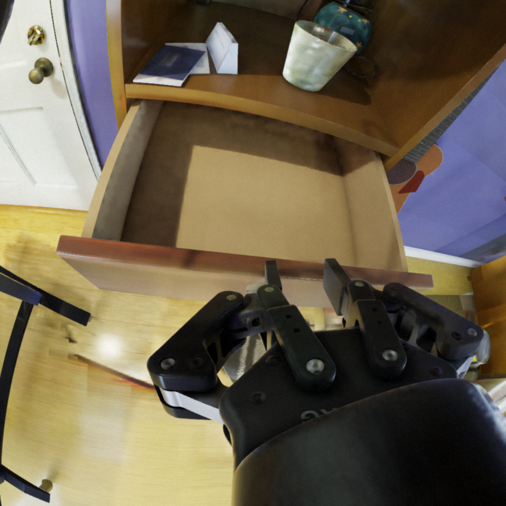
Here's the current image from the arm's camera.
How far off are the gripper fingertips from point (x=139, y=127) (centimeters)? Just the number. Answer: 25.0
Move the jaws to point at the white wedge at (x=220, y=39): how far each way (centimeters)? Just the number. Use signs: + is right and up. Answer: (-6.9, 22.6)
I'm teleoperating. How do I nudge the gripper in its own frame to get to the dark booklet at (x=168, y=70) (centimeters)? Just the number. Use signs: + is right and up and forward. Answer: (-12.1, 17.8, 12.3)
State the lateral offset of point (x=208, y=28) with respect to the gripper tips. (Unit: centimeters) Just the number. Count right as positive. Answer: -9.9
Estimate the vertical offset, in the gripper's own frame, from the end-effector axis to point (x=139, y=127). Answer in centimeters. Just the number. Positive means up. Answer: 11.8
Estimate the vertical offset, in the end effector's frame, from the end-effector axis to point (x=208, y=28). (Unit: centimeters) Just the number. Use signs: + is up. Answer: 29.0
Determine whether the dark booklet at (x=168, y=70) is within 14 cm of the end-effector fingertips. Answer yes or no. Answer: No
